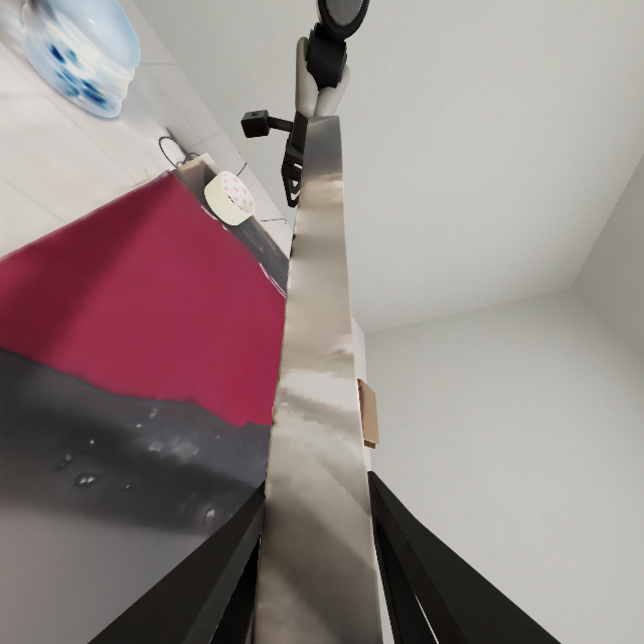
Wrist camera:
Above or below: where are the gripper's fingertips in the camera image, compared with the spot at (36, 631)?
above
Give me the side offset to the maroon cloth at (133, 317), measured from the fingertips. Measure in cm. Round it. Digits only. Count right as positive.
-24
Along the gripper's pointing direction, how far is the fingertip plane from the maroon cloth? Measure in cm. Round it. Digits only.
15
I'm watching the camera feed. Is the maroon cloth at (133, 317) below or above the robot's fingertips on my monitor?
above
